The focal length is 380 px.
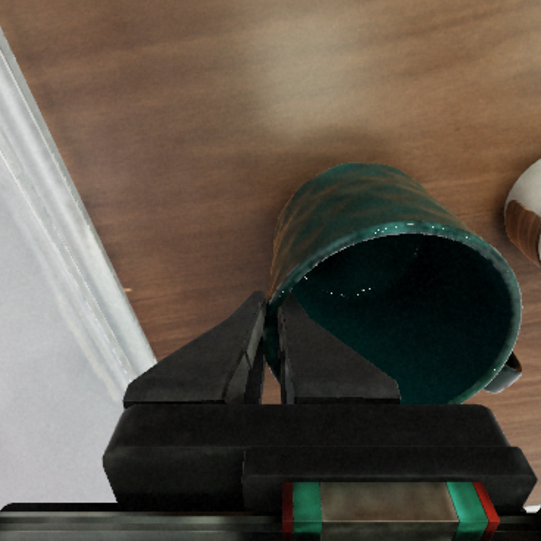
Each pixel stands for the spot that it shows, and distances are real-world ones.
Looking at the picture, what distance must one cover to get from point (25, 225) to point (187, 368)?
24.5 centimetres

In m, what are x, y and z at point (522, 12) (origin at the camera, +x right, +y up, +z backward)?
(0.117, 0.119, -0.164)

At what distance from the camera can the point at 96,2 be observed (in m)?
0.165

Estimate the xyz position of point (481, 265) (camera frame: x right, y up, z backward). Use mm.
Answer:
(76, 2, -134)

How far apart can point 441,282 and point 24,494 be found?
26.8cm

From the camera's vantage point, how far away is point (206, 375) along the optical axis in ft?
0.257

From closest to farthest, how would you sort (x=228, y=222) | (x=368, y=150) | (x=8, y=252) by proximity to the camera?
(x=368, y=150)
(x=228, y=222)
(x=8, y=252)

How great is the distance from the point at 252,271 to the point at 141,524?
0.184m

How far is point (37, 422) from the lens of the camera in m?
0.256

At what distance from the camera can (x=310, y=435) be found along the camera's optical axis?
0.065 metres

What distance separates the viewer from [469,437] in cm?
6.4

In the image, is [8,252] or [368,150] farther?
[8,252]

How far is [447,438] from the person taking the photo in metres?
0.064

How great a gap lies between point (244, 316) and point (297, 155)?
0.117 m

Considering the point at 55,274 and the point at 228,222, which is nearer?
the point at 228,222

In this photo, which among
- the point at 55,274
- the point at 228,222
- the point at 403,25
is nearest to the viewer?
the point at 403,25

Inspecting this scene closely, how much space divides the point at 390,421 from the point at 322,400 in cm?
1.3

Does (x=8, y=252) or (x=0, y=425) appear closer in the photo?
(x=0, y=425)

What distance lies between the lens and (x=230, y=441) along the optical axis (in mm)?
65

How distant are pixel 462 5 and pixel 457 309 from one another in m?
0.138

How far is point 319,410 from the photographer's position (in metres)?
0.069

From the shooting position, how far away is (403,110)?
0.188 m

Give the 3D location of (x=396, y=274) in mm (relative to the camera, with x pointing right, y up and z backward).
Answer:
(71, -2, -209)
